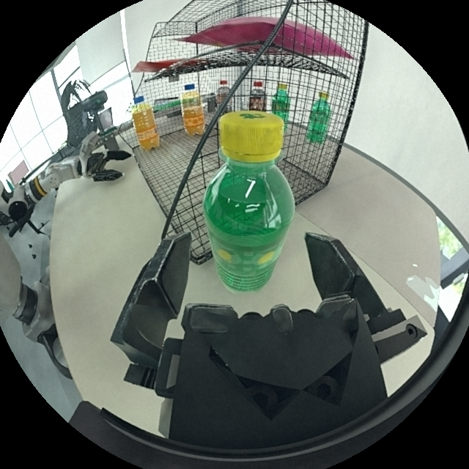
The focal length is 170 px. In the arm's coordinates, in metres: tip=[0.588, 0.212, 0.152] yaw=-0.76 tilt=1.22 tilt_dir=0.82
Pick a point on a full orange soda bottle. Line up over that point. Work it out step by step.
Full orange soda bottle: pixel (150, 138)
Spot straight below the gripper: (245, 283)
Gap right in the picture ≈ -0.243 m
Gap up in the picture ≈ 0.372 m
Picture right, in the arm's axes = (cos(yaw), sin(yaw)) = (cos(-0.76), sin(-0.76)) = (0.725, -0.689)
Picture up, in the arm's axes = (-sin(yaw), cos(yaw)) = (0.689, 0.725)
Move = gap right · picture right + gap up · picture up = -0.243 · (0.725, -0.689) + 0.372 · (0.689, 0.725) = (0.080, 0.437) m
New position = tip + move = (0.588, 0.212) + (0.080, 0.437) = (0.668, 0.649) m
Distance to move = √(0.080² + 0.437²) = 0.444 m
Already lined up (within 0.02 m)? 0.444 ≥ 0.02, so no
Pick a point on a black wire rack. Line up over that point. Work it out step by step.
Black wire rack: pixel (254, 60)
Spot straight below the gripper: (245, 283)
Gap right in the picture ≈ 0.004 m
Gap up in the picture ≈ 0.064 m
Picture right, in the arm's axes = (cos(yaw), sin(yaw)) = (cos(-0.76), sin(-0.76)) = (0.725, -0.689)
Picture up, in the arm's axes = (-sin(yaw), cos(yaw)) = (0.689, 0.725)
Move = gap right · picture right + gap up · picture up = 0.004 · (0.725, -0.689) + 0.064 · (0.689, 0.725) = (0.047, 0.044) m
New position = tip + move = (0.588, 0.212) + (0.047, 0.044) = (0.635, 0.256) m
Distance to move = √(0.047² + 0.044²) = 0.064 m
Already lined up (within 0.02 m)? 0.064 ≥ 0.02, so no
